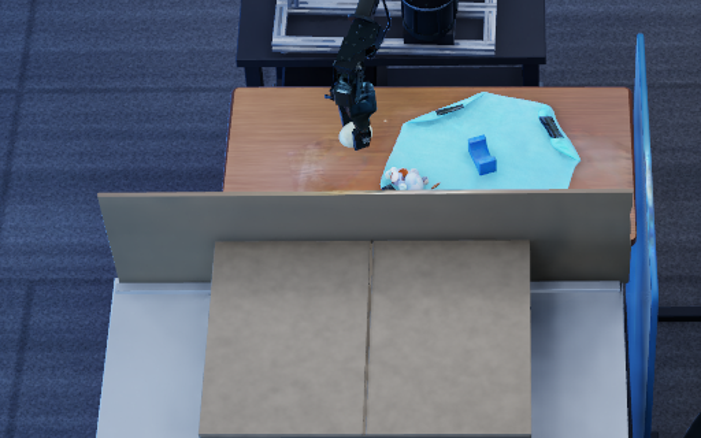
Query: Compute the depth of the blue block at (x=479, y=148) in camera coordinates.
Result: Maybe 14.7 ft.
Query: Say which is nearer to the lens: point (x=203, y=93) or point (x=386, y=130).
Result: The closer one is point (x=386, y=130).
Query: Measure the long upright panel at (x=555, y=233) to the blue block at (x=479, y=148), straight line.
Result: They're about 0.8 ft apart.
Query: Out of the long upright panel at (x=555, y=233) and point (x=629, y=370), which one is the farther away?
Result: It's point (x=629, y=370).
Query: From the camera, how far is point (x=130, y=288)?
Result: Point (x=130, y=288) sits about 14.7 ft away.
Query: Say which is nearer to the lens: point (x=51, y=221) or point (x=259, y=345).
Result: Point (x=259, y=345) is in front.
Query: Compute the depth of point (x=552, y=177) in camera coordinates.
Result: Maybe 14.6 ft.
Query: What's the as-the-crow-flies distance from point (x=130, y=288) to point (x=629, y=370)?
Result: They're about 3.5 ft apart.
